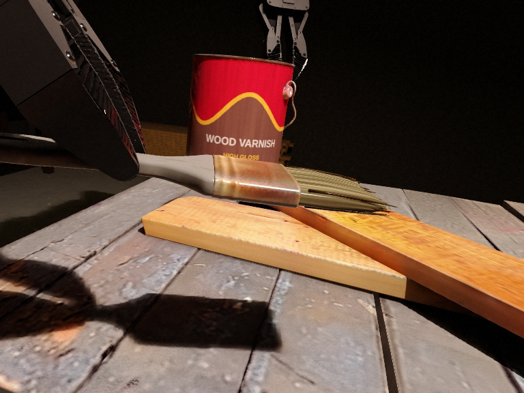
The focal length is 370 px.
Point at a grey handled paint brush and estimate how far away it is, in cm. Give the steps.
Pixel: (346, 192)
Edges: (140, 166), (377, 198)
Apparent size = √((377 - 140)² + (198 - 166)²) = 239 px
Actual size ≈ 11.4 cm
Depth = focal length × actual size / apparent size = 370 × 11.4 / 239 = 17.6 cm
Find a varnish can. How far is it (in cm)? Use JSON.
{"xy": [228, 101], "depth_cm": 55.9}
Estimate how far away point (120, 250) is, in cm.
34.9
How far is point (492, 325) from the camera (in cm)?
29.0
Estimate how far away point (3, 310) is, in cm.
25.5
